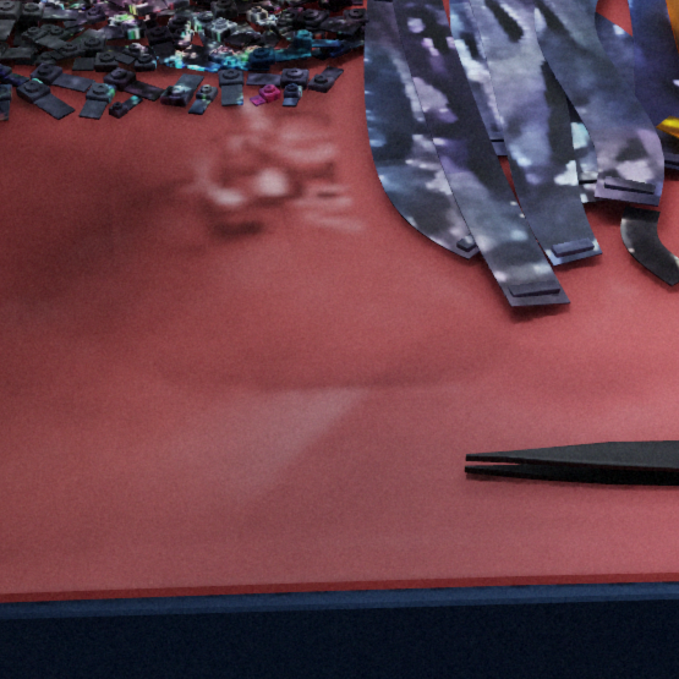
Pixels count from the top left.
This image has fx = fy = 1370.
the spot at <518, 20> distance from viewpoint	0.431 meters
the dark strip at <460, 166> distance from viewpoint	0.375 meters
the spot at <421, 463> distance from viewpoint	0.300 meters
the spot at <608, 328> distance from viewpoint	0.334 meters
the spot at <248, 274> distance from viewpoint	0.351 meters
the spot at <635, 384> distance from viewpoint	0.319 meters
